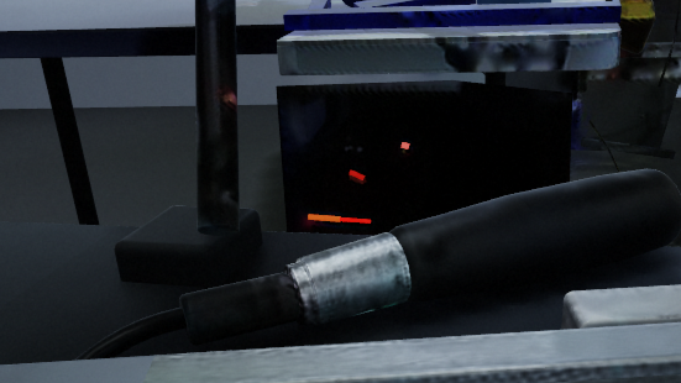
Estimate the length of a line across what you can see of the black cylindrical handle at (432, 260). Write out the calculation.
Physical size ≈ 2.8 cm
Edge pixels: (423, 220), (441, 297)
Size in the image = √((441 − 423)² + (297 − 220)²) = 79 px
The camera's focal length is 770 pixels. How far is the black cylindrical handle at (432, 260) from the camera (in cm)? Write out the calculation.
Depth = focal length × physical size / size in the image = 770 × 2.8 / 79 = 27.3 cm
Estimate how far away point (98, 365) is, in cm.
15.3
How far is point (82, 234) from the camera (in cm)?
37.0
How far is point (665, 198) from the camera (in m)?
0.30
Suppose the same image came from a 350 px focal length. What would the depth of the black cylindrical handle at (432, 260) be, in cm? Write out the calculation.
Depth = focal length × physical size / size in the image = 350 × 2.8 / 79 = 12.4 cm
